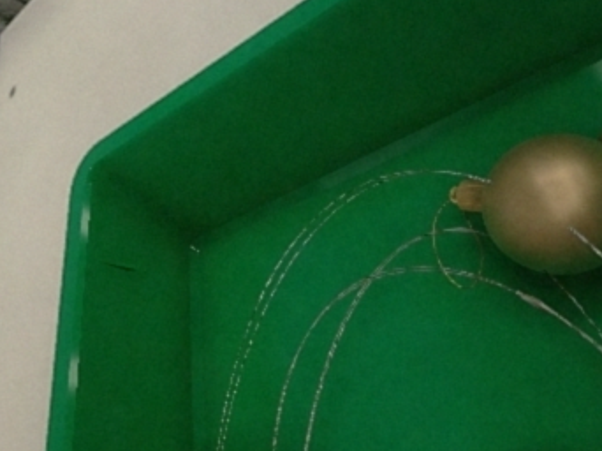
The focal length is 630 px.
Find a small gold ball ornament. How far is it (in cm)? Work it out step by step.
Position in the image: (590, 185)
Edges: (519, 264), (571, 134)
Apparent span = sqrt((571 - 519)**2 + (264 - 134)**2) = 140 px
Actual span ~ 3.1 cm
Distance = focal length * actual span / apparent span = 630 * 3.1 / 140 = 13.9 cm
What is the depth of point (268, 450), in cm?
19.7
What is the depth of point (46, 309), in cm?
33.7
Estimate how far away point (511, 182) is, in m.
0.141
